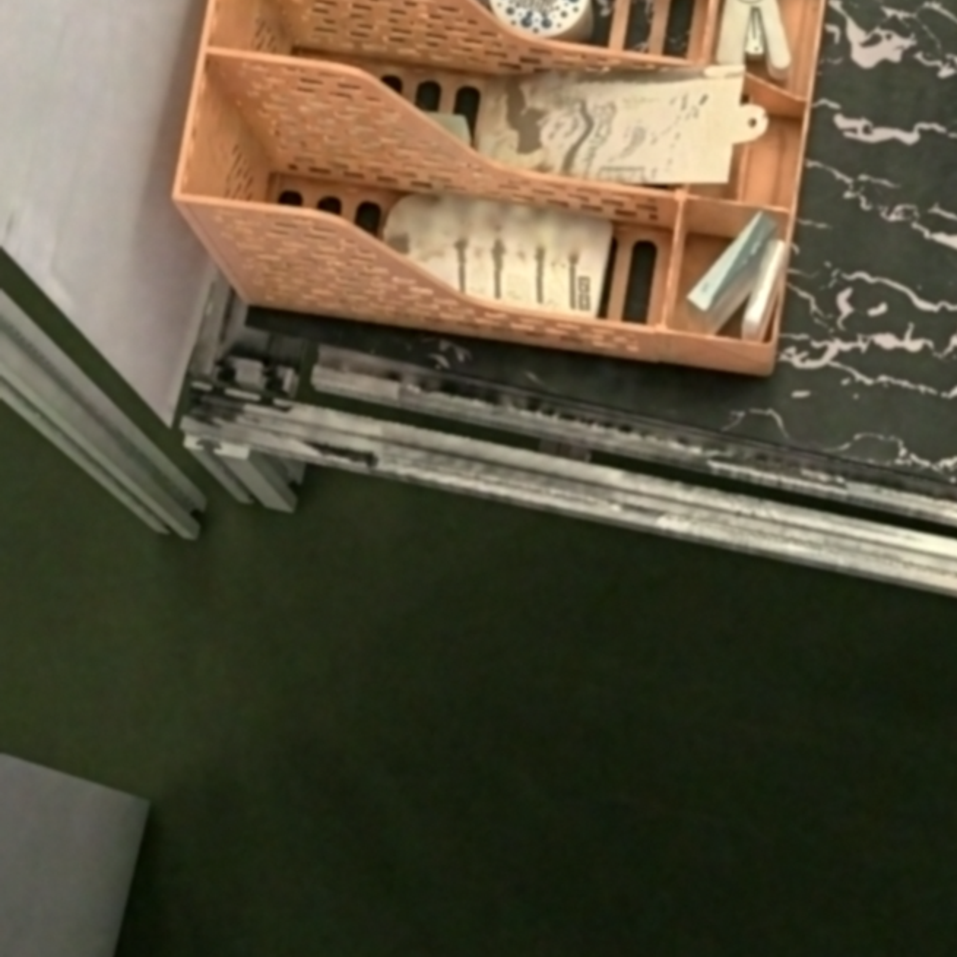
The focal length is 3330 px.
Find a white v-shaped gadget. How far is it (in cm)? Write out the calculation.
Pixel: (750, 29)
Endpoints: (721, 16), (782, 26)
Apparent span = √((782 − 721)² + (26 − 16)²) = 62 px
True span ≈ 3.7 cm
Depth = focal length × true span ÷ apparent span = 3330 × 3.7 ÷ 62 = 198.7 cm
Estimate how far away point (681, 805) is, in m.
2.245
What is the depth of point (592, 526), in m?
2.286
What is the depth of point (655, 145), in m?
1.953
